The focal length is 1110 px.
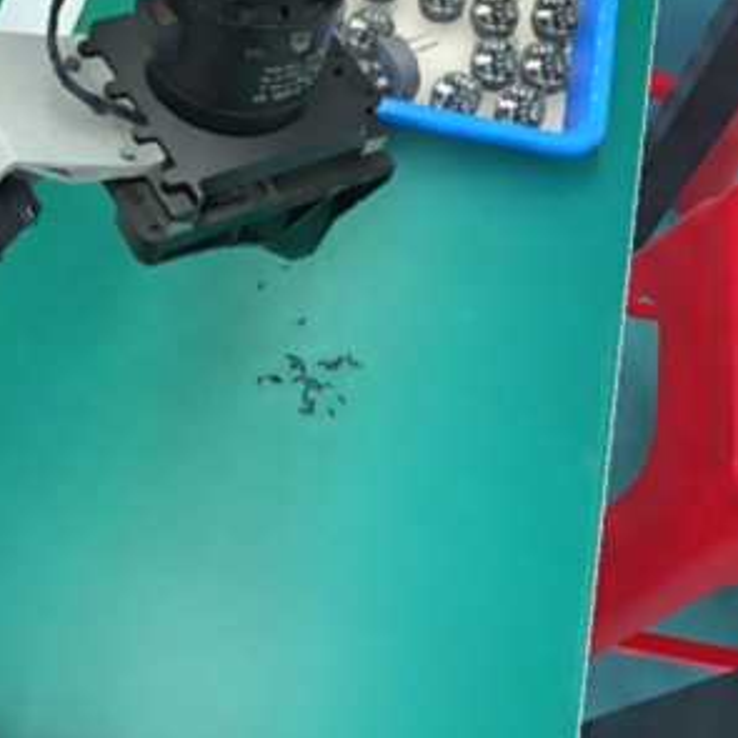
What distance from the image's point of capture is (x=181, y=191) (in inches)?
13.14

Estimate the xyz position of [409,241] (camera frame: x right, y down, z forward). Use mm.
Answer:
(19, -62, 528)

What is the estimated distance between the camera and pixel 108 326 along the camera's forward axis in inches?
19.44

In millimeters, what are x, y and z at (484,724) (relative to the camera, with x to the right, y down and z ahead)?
(44, 137, 451)

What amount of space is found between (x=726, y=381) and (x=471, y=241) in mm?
336

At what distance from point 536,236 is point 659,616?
513mm

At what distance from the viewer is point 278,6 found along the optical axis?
31.0 centimetres

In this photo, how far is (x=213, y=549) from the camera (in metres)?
0.463

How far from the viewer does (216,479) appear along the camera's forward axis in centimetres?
47.4

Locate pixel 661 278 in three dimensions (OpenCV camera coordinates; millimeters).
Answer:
(240, -76, 929)

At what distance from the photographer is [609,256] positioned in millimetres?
537

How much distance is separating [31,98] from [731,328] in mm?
603

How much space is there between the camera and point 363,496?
479 mm

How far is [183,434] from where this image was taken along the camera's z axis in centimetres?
48.0

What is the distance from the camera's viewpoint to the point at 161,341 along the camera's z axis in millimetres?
494

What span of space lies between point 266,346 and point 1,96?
207 millimetres
